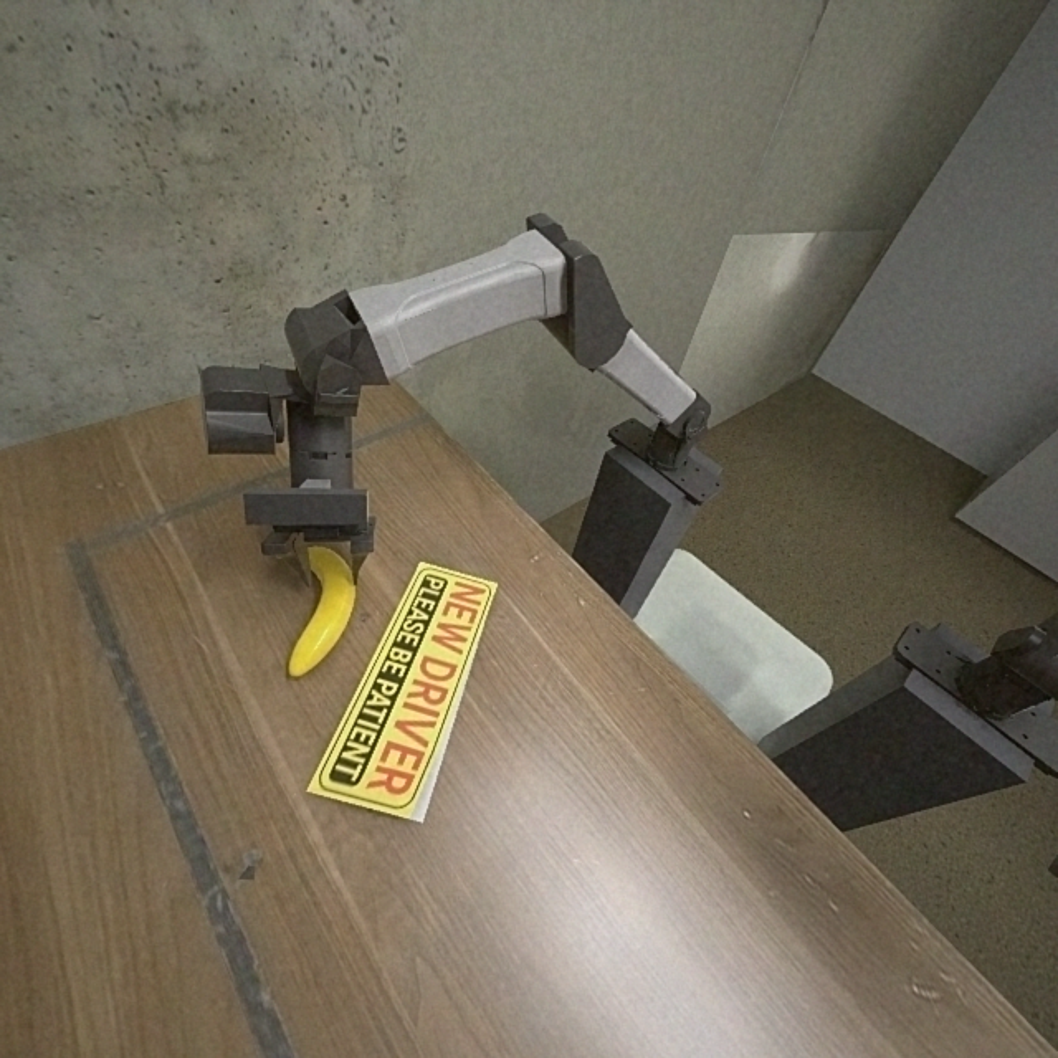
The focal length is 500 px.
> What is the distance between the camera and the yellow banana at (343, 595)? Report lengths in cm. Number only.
54.4
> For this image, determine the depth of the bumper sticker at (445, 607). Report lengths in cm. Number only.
58.4
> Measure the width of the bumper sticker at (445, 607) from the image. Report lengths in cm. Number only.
10.0
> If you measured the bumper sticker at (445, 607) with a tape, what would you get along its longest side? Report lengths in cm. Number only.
26.2
